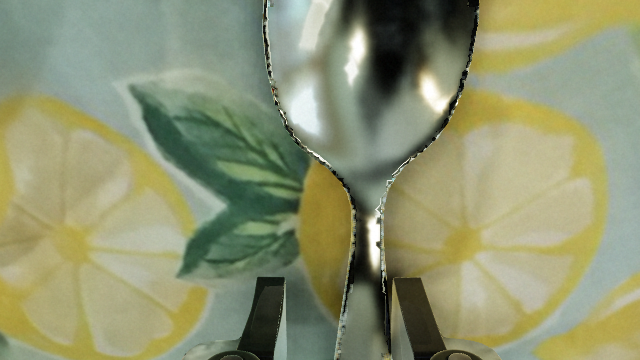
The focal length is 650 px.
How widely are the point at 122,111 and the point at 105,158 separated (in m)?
0.014

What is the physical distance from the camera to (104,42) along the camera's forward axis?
0.140 metres

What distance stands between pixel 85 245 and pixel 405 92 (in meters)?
0.090

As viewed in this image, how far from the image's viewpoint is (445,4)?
0.128 meters

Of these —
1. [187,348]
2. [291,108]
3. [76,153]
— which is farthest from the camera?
[187,348]

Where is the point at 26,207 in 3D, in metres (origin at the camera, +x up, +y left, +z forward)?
(-0.007, 0.073, 0.162)

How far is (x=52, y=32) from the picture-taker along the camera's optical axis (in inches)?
5.47

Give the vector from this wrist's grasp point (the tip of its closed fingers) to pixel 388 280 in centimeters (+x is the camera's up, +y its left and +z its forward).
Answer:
(0.8, -1.3, 0.1)

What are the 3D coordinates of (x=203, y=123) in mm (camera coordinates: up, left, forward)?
(13, 27, 148)

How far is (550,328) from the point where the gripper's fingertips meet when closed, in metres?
0.055

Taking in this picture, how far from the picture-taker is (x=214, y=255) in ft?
0.544

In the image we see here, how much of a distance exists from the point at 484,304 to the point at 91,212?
103 millimetres

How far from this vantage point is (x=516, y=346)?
175mm

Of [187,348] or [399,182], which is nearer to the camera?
[399,182]

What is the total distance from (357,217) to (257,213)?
2.8 centimetres

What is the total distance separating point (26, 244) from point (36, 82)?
0.046 metres

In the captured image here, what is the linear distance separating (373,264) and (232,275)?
4.0 cm

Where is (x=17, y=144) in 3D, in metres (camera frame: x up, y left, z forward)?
(0.008, 0.072, 0.154)

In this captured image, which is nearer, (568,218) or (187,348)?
(568,218)

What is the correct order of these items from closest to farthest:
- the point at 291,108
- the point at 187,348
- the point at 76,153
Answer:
the point at 291,108 < the point at 76,153 < the point at 187,348

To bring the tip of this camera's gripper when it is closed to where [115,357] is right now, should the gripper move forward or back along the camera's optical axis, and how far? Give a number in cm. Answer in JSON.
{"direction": "forward", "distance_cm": 1.9}

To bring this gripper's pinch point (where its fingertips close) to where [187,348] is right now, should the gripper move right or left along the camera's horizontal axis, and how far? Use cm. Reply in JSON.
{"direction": "left", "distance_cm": 4.2}

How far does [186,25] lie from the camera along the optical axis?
0.137 m

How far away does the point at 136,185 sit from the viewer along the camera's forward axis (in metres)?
0.157

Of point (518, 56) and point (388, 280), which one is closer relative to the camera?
point (518, 56)

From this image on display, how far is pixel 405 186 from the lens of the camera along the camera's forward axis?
0.503 feet

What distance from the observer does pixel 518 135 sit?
146 mm
